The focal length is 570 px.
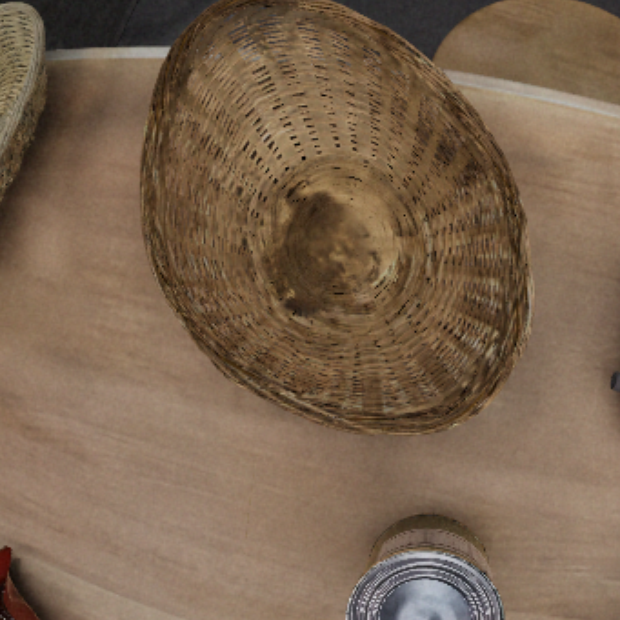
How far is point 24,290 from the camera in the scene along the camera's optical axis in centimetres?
36.4

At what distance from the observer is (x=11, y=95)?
0.389m

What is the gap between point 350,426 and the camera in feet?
0.768

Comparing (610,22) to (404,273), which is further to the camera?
(610,22)

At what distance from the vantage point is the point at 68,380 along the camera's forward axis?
0.345 meters

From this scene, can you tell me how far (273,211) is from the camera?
323 millimetres

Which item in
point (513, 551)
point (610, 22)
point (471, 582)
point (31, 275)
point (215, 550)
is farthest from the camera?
point (610, 22)

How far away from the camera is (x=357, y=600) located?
217 millimetres

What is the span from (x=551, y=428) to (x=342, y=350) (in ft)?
0.395

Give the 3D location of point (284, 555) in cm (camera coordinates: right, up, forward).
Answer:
(-1.8, -13.6, 29.8)

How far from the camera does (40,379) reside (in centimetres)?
35.1

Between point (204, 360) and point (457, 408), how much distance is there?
15.6 centimetres

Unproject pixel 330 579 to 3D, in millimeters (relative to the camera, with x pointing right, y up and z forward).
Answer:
(6, -148, 290)

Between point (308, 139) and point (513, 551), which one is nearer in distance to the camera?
point (513, 551)

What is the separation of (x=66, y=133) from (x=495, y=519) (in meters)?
0.378

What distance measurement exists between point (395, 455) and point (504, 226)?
0.132 metres

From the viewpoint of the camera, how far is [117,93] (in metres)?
0.372
